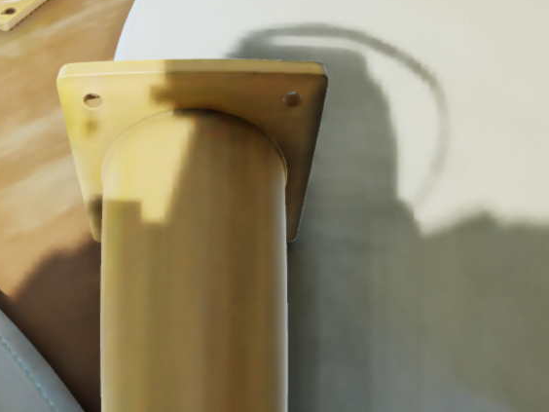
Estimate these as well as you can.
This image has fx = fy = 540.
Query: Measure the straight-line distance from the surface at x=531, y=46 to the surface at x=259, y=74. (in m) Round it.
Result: 0.18 metres
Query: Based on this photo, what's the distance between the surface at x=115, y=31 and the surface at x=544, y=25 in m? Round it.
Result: 0.21 metres
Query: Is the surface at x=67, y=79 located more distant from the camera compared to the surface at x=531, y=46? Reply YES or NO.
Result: NO
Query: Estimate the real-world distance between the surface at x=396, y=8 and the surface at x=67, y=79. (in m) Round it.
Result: 0.17 metres
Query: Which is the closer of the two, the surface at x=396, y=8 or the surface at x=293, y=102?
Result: the surface at x=293, y=102
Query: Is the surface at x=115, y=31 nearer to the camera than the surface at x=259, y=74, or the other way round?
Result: the surface at x=259, y=74
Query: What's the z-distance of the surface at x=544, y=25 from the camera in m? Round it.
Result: 0.24 metres
